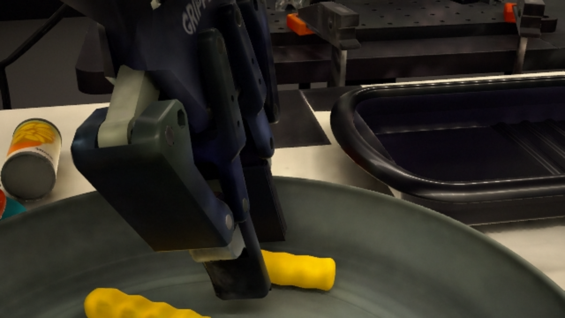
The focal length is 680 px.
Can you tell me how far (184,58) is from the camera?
20.9cm

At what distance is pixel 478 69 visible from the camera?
23.39 inches

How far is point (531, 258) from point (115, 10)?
22.5cm

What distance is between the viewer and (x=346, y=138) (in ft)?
1.210

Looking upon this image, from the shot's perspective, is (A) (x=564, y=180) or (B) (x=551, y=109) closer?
(A) (x=564, y=180)

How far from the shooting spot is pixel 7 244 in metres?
0.276

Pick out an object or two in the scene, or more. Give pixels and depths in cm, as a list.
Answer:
- yellow fry [319,271]: 27.8 cm
- small can [36,155]: 35.8 cm

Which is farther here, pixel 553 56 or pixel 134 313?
pixel 553 56

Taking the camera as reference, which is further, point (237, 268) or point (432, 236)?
point (432, 236)

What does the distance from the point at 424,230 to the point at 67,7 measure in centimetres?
51.3

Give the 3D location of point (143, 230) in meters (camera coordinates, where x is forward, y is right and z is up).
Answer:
(0.213, -0.044, -0.023)

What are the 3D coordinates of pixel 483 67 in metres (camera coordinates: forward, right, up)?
(0.594, 0.176, 0.080)

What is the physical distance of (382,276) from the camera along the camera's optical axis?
0.289 m

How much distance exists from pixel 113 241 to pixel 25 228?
37 mm

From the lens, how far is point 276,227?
289 millimetres

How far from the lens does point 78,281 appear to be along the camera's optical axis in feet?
0.948

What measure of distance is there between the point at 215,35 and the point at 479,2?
0.547 m

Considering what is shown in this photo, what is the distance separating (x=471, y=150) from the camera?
42.1 cm
